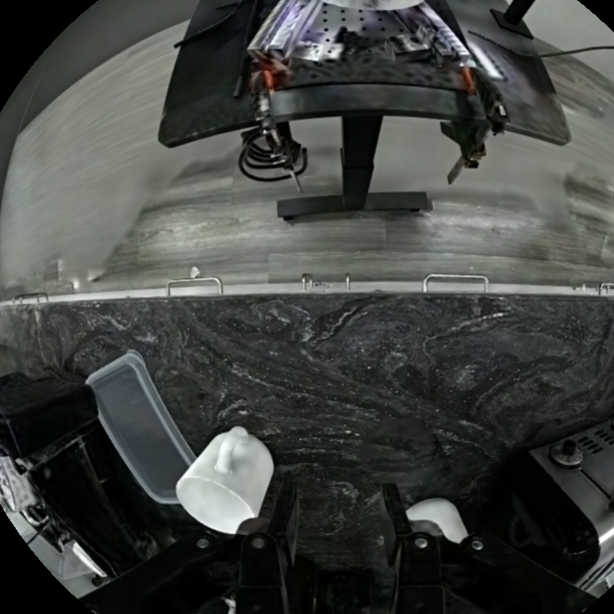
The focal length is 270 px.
find the forward offset of the black box at pixel column 58, row 403 from the fingertips along the gripper's pointing direction
(Unit: cm) Answer: Approximately 8.1 cm.
Find: distance between gripper tips and the plastic food tub lid at pixel column 128, row 408. (Unit: cm) Answer: I estimate 31.9 cm.
Is the gripper pointing at the white cup at pixel column 243, row 462 tightly enough, meaning within 5 cm? Answer: No.
Left/right offset of the black box at pixel column 58, row 403 with respect to the end effector? (Unit: cm) Answer: 34.7 cm to the left or so.
